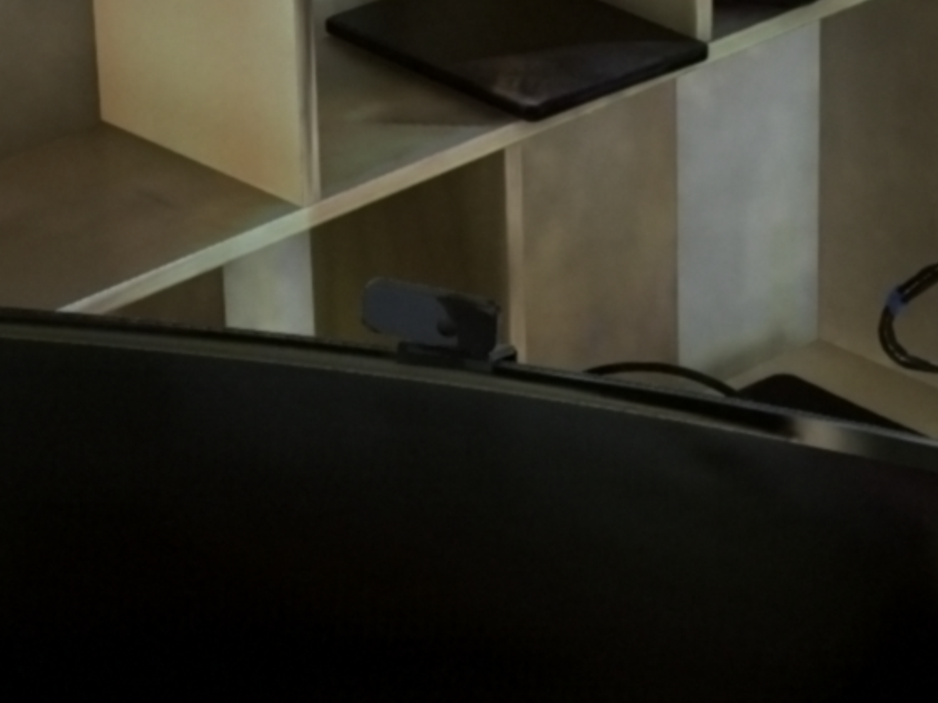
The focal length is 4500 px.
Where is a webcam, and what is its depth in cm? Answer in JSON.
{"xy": [399, 304], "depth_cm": 279.6}
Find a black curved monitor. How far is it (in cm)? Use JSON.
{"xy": [115, 516], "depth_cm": 290.6}
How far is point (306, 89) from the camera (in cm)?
310.9
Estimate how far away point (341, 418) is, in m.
2.85
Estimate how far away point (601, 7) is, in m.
3.42
